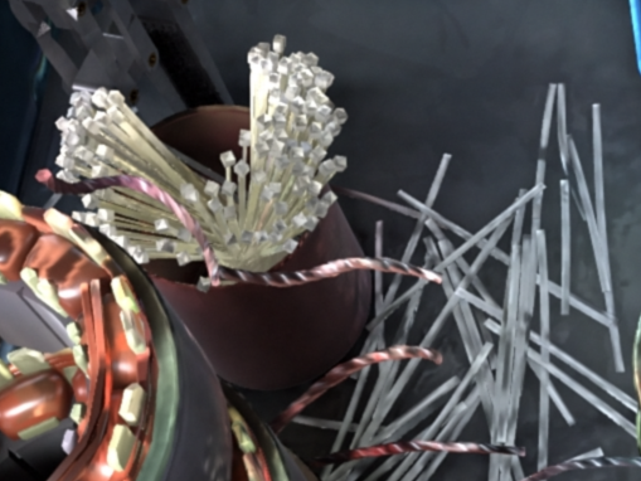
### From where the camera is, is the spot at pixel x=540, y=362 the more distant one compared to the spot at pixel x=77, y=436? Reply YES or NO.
YES.

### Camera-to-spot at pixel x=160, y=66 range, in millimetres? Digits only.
646

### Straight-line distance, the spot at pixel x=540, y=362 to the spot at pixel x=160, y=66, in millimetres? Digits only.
201

